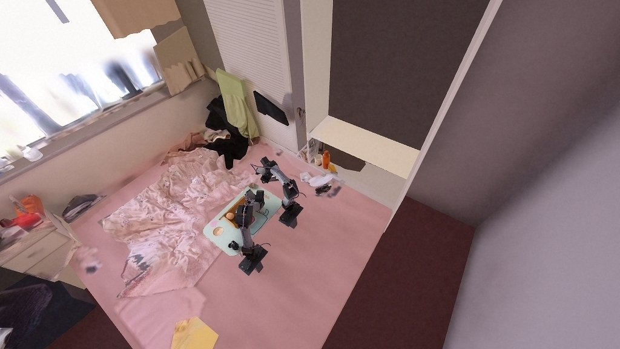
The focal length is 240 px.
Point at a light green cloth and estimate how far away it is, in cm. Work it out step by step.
Pixel: (240, 115)
Endpoints: (228, 72), (246, 137)
Size in pixels = sqrt((246 - 228)^2 + (137 - 72)^2) = 67 px
Real size ≈ 73.2 cm
Distance = focal length * real size / size in pixels = 240 * 73.2 / 67 = 262.2 cm
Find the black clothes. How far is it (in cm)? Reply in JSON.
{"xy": [218, 122], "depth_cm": 281.4}
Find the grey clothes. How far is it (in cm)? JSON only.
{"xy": [81, 204], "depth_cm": 216.2}
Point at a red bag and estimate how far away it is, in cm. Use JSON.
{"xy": [32, 220], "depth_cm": 179.4}
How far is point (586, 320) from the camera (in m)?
0.89
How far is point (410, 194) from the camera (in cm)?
277.2
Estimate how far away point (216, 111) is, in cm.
273.4
